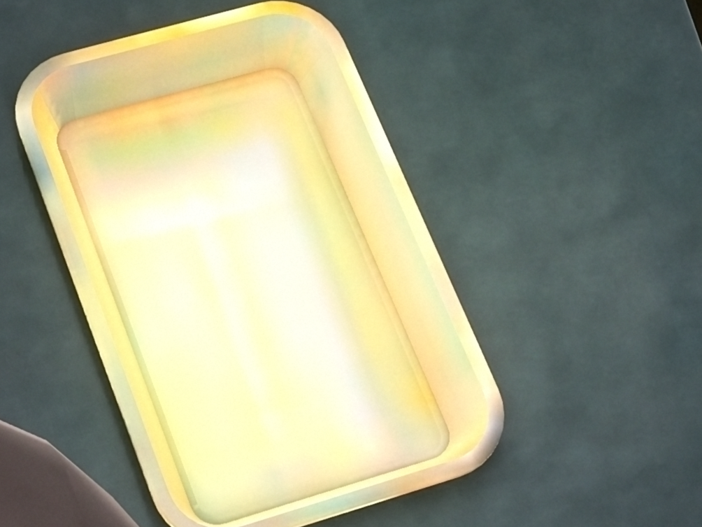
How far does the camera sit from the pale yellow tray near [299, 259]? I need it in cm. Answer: 98 cm.
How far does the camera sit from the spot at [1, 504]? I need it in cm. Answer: 38 cm.
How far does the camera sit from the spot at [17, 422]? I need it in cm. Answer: 94 cm.
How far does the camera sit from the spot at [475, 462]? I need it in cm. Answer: 93 cm.
